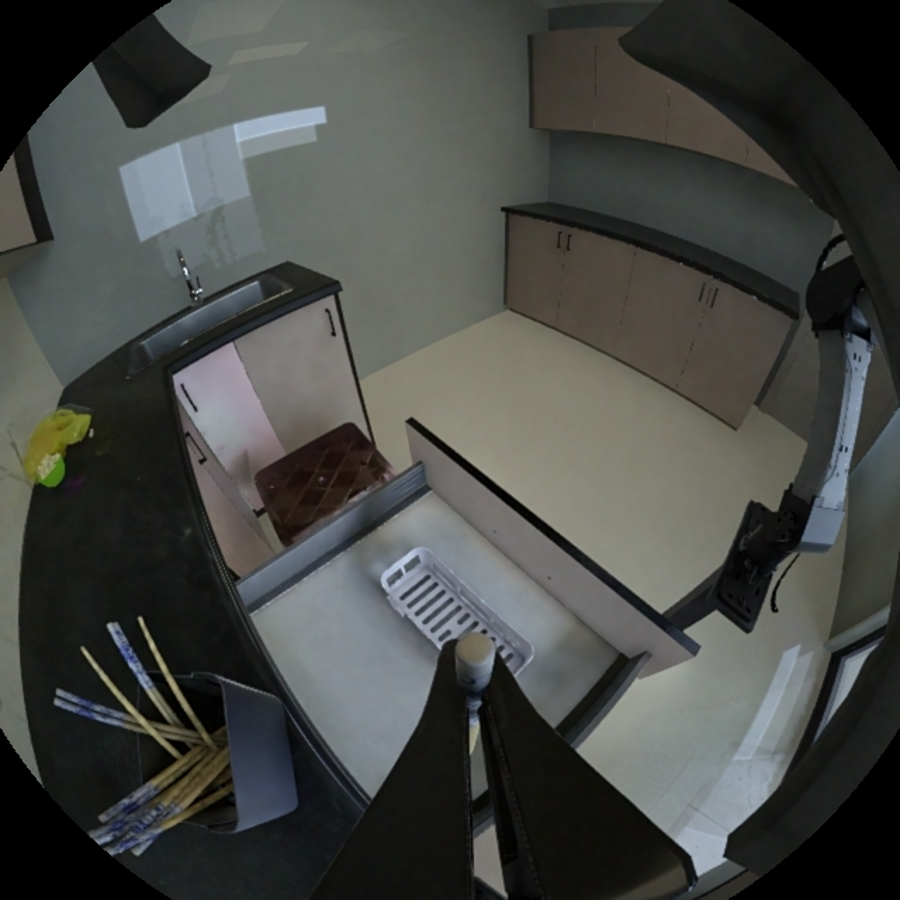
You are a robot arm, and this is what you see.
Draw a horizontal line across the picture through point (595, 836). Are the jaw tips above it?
Yes
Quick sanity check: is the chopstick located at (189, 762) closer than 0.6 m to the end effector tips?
Yes
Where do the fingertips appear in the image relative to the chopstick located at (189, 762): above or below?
Above
